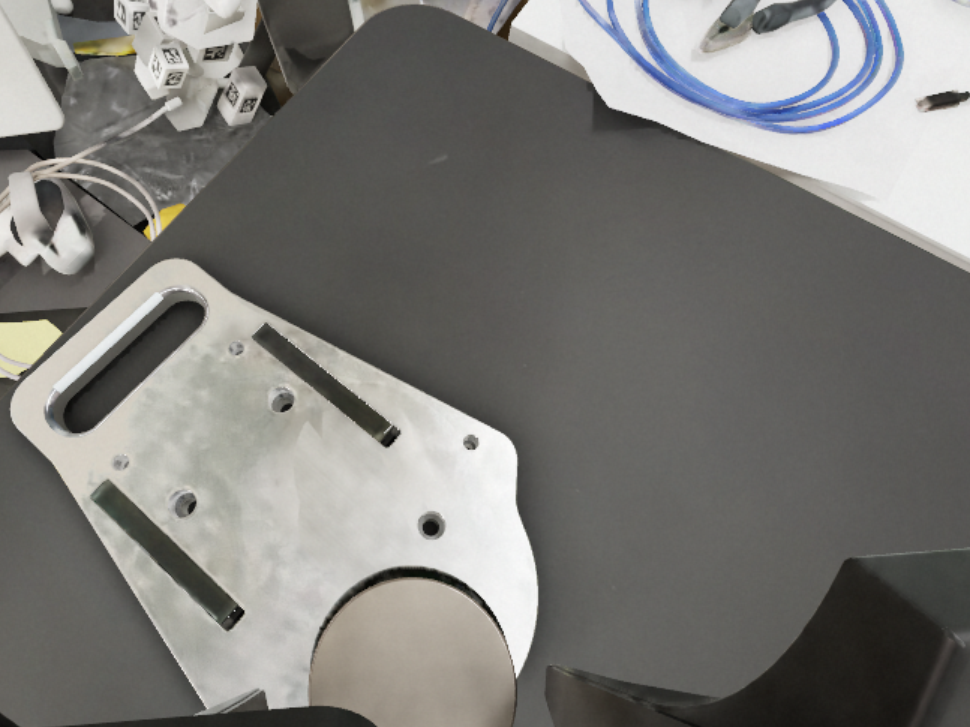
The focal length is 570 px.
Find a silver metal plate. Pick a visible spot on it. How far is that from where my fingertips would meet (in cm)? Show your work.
Where the fingertips would meet: at (407, 690), depth ≈ 14.9 cm
Silver metal plate: at (342, 504), depth ≈ 27.8 cm
Ahead = object depth − fingertip depth = 27.8 − 14.9 = 12.9 cm
Right of the fingertips ≈ -3.1 cm
Down from the fingertips ≈ -2.5 cm
Total distance = √(ahead² + right² + down²) = √(12.9² + (-3.1)² + (-2.5)²) = 13.5 cm
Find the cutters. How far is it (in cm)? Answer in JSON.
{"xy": [733, 23], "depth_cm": 43.2}
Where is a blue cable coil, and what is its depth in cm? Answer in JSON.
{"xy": [690, 89], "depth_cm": 40.4}
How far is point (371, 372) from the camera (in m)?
0.300
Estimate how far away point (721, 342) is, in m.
0.329
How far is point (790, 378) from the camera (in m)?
0.322
